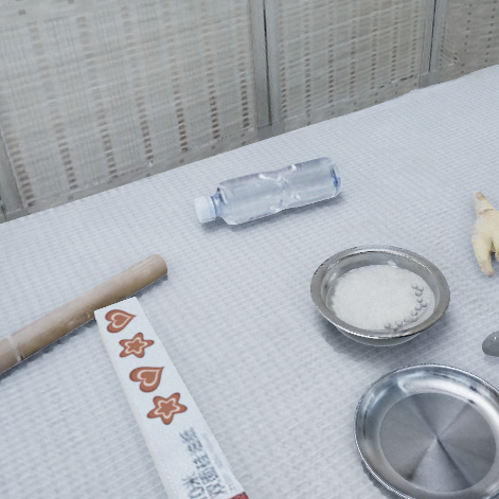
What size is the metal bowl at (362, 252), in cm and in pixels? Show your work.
True size ≈ 13.5 cm
Edge pixels: (311, 295), (450, 295)
Size in pixels = 450 − 311 = 139 px
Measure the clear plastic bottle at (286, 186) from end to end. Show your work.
True size ≈ 16.1 cm
Edge pixels: (214, 206), (339, 173)
Size in pixels = √((339 − 214)² + (206 − 173)²) = 129 px
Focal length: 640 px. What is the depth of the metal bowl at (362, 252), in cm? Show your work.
Depth = focal length × true size ÷ size in pixels = 640 × 13.5 ÷ 139 = 62.2 cm
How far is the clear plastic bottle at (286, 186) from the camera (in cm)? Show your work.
Depth = focal length × true size ÷ size in pixels = 640 × 16.1 ÷ 129 = 79.9 cm
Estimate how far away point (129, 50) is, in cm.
91.0
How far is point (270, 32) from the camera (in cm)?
107.3
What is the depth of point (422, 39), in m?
1.38
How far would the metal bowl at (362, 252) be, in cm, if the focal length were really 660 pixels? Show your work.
Depth = focal length × true size ÷ size in pixels = 660 × 13.5 ÷ 139 = 64.1 cm
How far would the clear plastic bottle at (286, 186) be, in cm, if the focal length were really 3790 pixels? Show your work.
Depth = focal length × true size ÷ size in pixels = 3790 × 16.1 ÷ 129 = 473.0 cm
